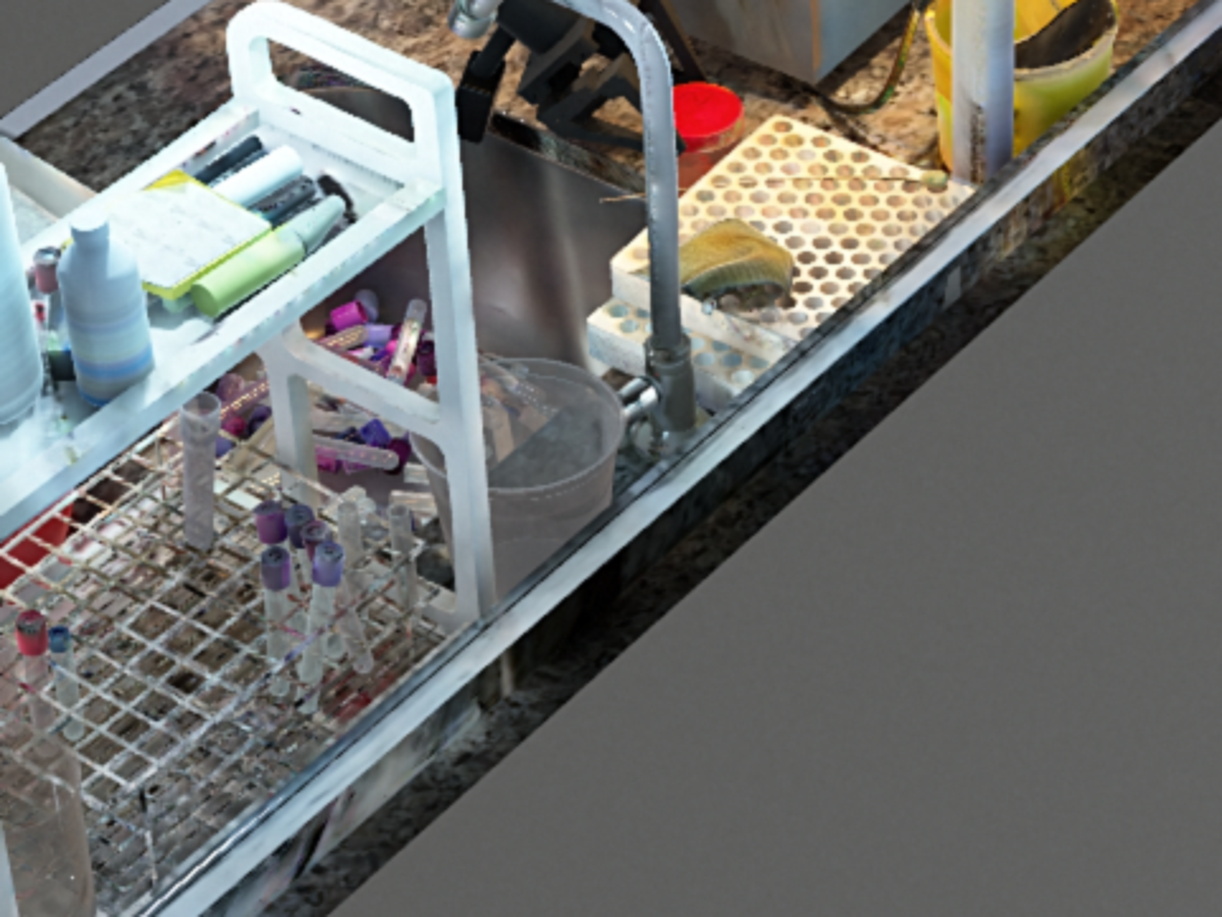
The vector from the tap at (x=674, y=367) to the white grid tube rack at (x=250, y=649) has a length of 35 cm.
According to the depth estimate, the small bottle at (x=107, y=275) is 243 cm from the camera.
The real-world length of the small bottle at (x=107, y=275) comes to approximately 10 cm.
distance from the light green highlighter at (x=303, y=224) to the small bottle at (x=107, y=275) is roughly 15 cm
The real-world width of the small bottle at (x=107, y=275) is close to 4 cm.
